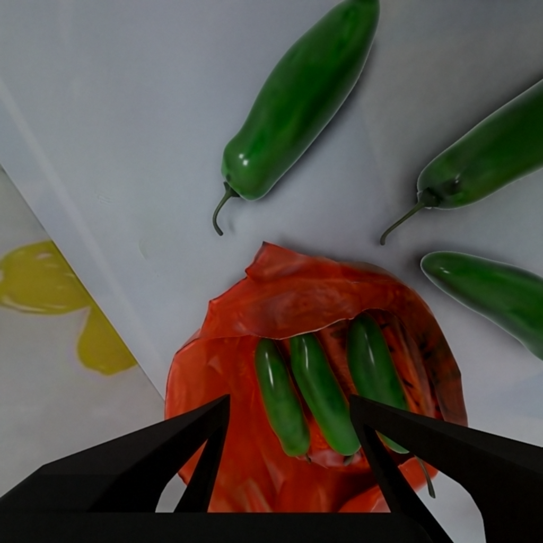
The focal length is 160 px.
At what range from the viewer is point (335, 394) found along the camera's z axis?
13.7 centimetres

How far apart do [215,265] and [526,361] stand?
0.288m

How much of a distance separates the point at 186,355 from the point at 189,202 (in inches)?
5.46

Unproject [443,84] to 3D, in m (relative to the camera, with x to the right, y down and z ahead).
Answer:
(0.113, -0.124, 0.106)

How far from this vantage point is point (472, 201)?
0.097 meters

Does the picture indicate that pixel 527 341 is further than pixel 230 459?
No

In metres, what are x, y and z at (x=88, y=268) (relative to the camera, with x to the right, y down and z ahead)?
(-0.237, -0.004, 0.207)

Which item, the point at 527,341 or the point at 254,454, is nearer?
the point at 527,341

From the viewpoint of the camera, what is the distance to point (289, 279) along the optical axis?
4.46 inches

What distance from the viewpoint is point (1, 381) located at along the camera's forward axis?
14.8 centimetres

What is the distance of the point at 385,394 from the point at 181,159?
0.264 meters

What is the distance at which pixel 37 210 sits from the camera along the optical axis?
20.1 centimetres

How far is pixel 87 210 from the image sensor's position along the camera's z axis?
0.609 ft

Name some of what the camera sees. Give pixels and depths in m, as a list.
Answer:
- green pepper (309,383): 0.135 m

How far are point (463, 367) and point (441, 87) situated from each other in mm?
222

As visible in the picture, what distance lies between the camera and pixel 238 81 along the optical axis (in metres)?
0.128

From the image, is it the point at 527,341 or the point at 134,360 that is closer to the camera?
the point at 527,341

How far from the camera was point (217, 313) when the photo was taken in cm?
13.0
